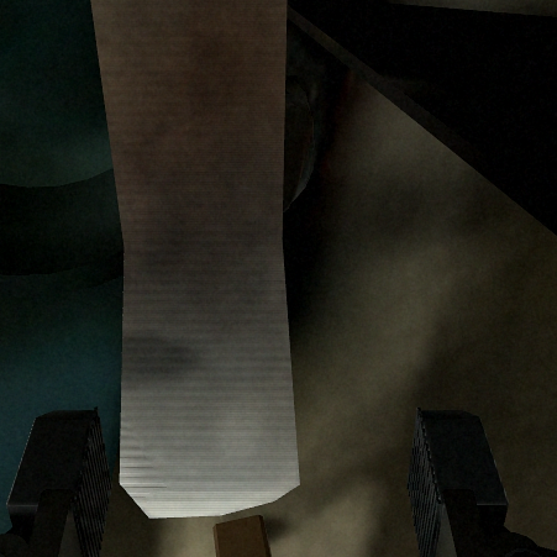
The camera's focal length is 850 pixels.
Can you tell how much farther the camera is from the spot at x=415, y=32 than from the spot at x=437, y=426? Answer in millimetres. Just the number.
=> 297
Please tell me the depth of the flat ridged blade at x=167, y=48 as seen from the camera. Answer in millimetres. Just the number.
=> 118
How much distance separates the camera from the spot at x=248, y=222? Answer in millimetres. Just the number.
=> 132
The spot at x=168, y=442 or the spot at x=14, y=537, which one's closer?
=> spot at x=14, y=537
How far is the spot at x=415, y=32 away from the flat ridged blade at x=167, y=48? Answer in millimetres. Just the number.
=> 319
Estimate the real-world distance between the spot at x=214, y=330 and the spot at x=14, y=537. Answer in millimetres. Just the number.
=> 51
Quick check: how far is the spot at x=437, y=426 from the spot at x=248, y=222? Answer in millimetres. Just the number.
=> 42
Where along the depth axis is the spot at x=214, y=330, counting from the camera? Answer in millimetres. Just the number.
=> 140
